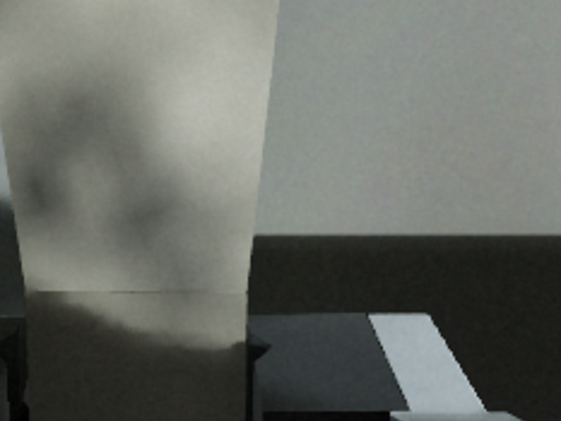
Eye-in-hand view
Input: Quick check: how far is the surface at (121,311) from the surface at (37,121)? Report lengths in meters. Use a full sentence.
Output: The vector from the surface at (121,311) to the surface at (37,121) has a length of 0.017m.
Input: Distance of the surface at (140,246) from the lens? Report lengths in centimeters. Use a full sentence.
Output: Looking through the camera, the surface at (140,246) is about 7.6cm away.
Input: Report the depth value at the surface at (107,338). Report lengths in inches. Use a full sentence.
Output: In camera coordinates, the surface at (107,338) has a depth of 3.0in.
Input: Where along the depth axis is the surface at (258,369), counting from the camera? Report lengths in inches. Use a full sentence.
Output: From the viewpoint of this photo, the surface at (258,369) is 2.6in away.
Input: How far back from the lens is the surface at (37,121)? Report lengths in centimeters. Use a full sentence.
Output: The range from the camera to the surface at (37,121) is 7.6cm.
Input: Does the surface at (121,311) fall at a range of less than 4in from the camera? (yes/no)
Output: yes
